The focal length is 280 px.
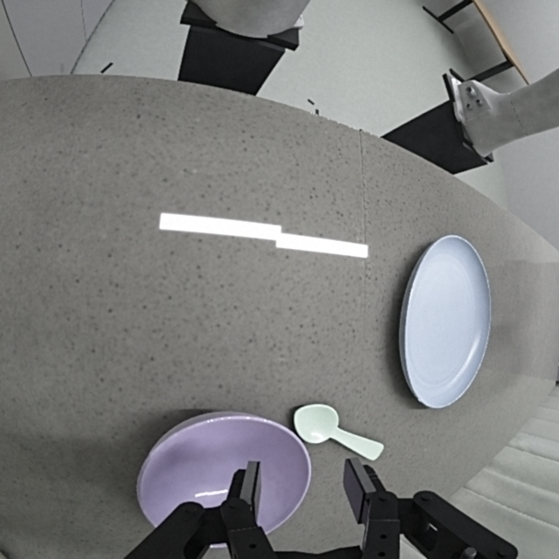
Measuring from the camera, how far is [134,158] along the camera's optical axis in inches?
7.73

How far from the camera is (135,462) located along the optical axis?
0.614 feet

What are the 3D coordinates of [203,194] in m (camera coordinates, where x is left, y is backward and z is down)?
(0.063, -0.220, -0.070)

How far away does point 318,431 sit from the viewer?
0.25 metres

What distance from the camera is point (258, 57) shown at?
32.5 cm

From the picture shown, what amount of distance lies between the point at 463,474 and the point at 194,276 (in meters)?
0.65

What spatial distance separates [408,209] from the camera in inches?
12.66

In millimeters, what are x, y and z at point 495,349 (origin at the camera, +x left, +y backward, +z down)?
(-430, -437, 140)

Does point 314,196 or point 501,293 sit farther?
point 501,293

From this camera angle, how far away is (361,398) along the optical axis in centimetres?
28.4

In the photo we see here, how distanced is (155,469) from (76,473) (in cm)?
9.0

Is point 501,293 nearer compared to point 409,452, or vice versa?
point 409,452

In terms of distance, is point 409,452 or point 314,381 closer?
point 314,381

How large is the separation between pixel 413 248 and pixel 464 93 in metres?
0.54

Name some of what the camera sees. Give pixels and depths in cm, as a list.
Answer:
- light blue plate (438, 289): 33.7 cm
- light green spoon (317, 425): 25.6 cm

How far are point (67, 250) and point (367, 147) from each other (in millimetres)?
321

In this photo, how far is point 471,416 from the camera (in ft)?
1.32

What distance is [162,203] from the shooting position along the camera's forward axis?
0.678 feet
